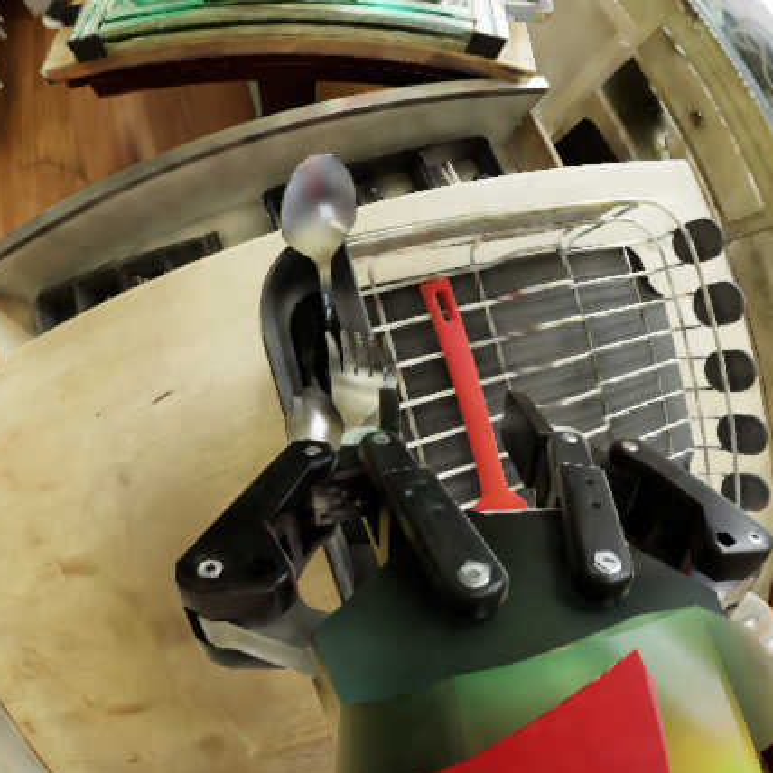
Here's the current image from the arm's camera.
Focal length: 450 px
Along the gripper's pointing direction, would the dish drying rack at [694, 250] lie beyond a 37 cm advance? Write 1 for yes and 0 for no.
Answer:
0
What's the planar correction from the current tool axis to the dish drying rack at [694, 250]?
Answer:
24.5 cm right and 6.9 cm up
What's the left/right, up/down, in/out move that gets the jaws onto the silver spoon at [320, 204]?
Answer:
5.6 cm left, 7.6 cm up and 8.8 cm forward
